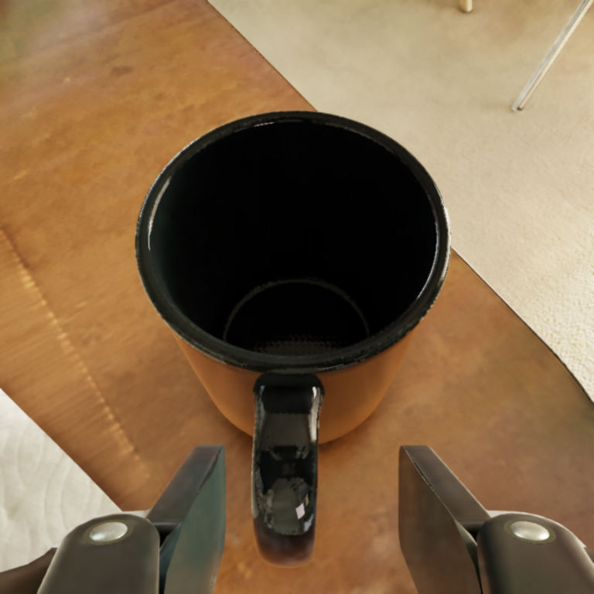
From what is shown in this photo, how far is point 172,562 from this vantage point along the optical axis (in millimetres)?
63

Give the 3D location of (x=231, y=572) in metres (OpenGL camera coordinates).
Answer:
(-0.023, -0.098, -0.176)

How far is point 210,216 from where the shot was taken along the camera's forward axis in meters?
0.165

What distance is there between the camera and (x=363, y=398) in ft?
0.497

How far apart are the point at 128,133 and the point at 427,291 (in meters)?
0.220

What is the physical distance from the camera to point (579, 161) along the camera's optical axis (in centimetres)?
127.8

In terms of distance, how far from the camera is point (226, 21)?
320mm

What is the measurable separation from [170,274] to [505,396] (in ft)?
0.476

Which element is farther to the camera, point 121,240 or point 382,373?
point 121,240

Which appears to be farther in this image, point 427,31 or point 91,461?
point 427,31

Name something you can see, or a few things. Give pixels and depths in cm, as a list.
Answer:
- thin metal rod (580, 9): 118.7 cm

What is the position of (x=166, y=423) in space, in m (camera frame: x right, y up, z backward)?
(-0.053, -0.051, -0.201)

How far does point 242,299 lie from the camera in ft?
0.712

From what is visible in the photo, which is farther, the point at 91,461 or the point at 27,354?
the point at 27,354

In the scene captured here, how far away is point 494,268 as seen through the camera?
1137 millimetres

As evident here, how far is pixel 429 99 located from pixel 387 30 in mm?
317

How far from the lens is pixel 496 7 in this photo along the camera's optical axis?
1573mm

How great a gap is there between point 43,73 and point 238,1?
1.553 metres
